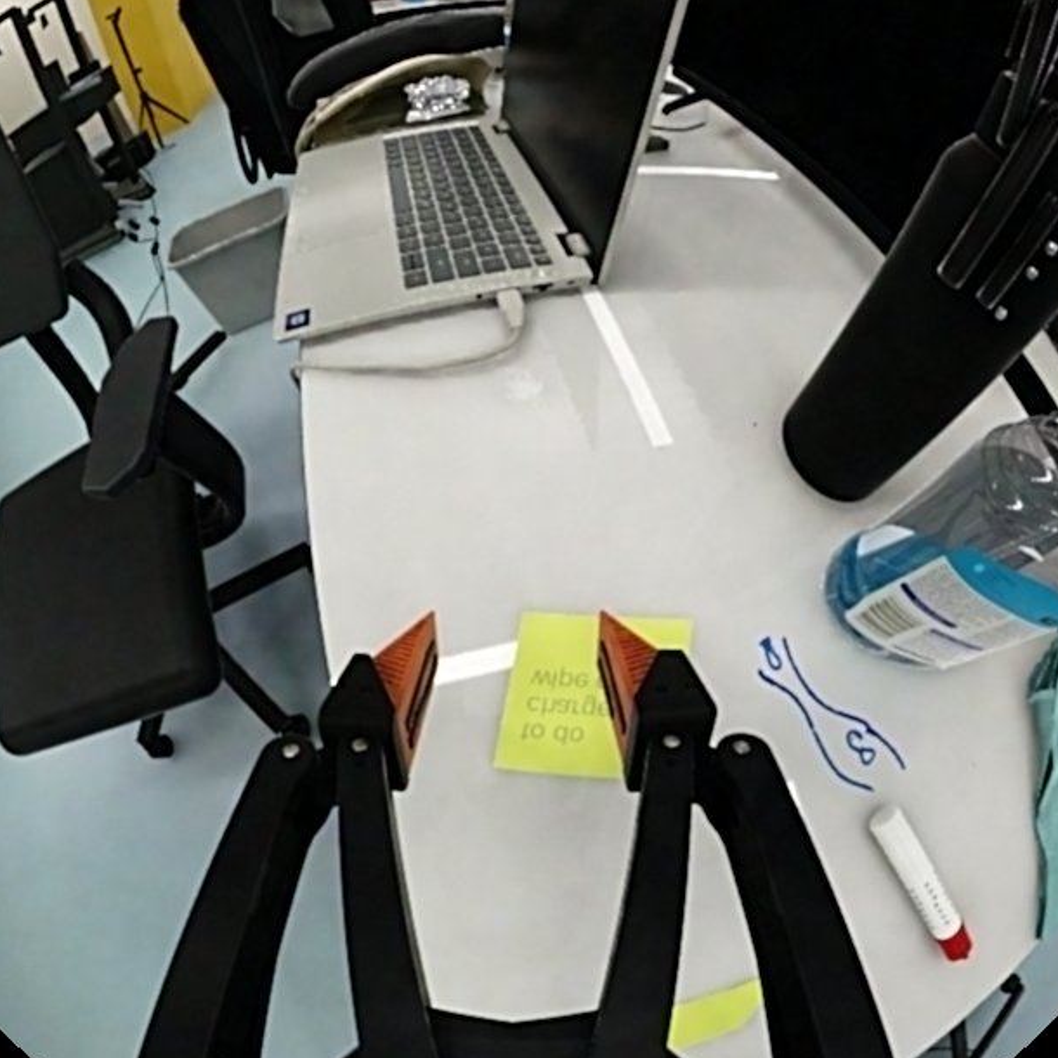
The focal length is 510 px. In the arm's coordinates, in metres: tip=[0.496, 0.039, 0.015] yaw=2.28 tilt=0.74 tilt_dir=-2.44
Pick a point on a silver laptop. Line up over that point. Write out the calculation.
Silver laptop: at (555, 151)
Where the gripper would land: (517, 655)
Error right in the picture ≈ 0.032 m
Error up in the picture ≈ 0.368 m
Picture right, in the arm's axes = (cos(yaw), sin(yaw)) = (cos(2.28), sin(2.28)) = (-0.651, 0.759)
Picture up, in the arm's axes = (-sin(yaw), cos(yaw)) = (-0.759, -0.651)
Move = error right · picture right + error up · picture up = 0.032 · (-0.651, 0.759) + 0.368 · (-0.759, -0.651) = (-0.300, -0.215) m
Goal = tip + move = (0.496, 0.039) + (-0.300, -0.215) = (0.196, -0.176) m
Distance to move = √((-0.300)² + (-0.215)²) = 0.369 m
Lined up already (within 0.02 m)? 0.369 ≥ 0.02, so no
